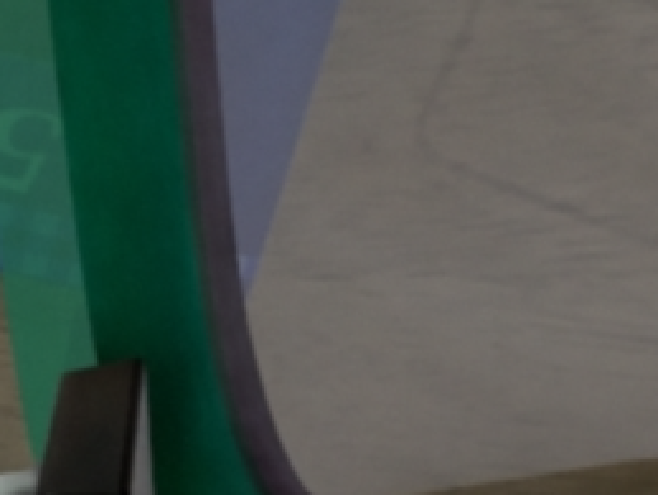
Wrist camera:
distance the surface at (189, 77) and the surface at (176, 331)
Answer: ~2.2 cm.
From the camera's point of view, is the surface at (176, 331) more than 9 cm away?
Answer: Yes.
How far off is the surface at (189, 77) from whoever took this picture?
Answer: ~13.7 cm.
